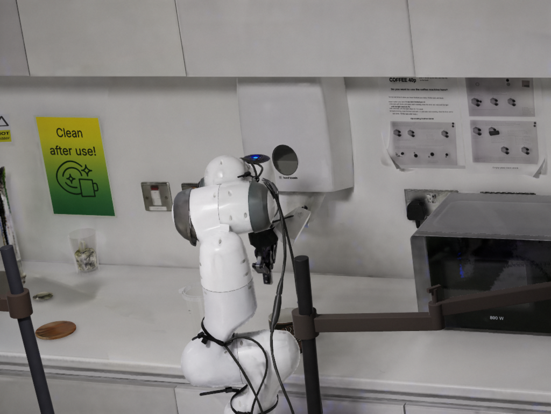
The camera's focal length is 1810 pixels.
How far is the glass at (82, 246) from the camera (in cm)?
519.9
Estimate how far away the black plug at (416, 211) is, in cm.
489.4
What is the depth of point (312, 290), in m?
4.73
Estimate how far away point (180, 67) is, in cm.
442.9
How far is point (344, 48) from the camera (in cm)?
422.9
